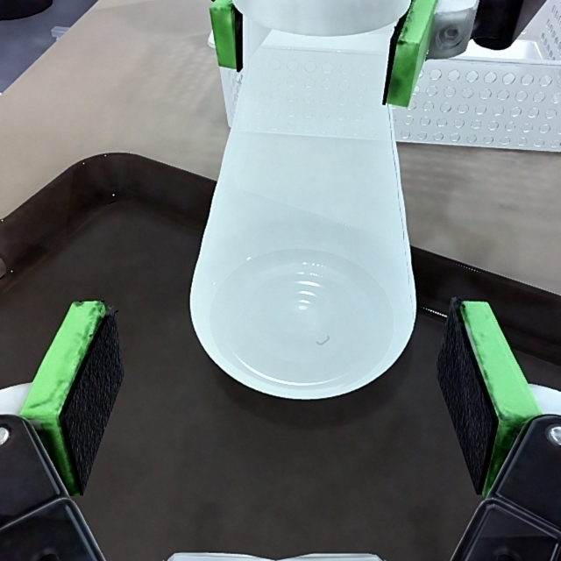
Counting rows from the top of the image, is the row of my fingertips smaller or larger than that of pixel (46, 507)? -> Smaller.
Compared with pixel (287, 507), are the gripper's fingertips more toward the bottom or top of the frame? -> Top.
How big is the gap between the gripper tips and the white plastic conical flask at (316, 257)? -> About 60 mm.
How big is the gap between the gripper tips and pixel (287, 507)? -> About 132 mm.
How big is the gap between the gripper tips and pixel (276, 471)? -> About 133 mm.
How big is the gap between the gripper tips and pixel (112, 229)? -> About 249 mm.
